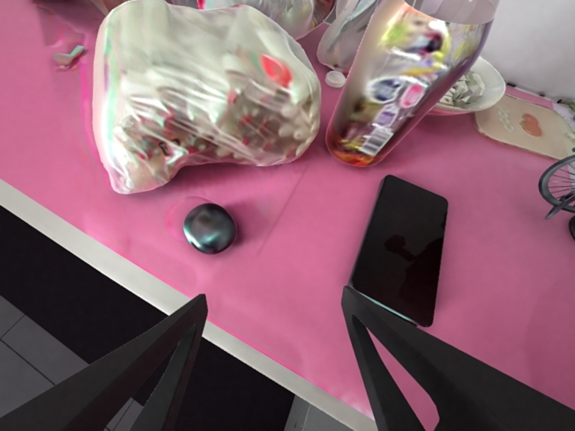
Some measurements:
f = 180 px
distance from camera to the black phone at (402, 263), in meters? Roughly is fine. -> 0.18 m
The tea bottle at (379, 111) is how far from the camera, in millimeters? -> 171 mm
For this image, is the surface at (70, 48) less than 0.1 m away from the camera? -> nope
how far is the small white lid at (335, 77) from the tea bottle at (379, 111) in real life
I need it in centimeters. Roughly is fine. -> 21 cm
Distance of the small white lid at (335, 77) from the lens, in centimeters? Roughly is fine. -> 32 cm
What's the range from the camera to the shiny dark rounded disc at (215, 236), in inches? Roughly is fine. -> 7 in
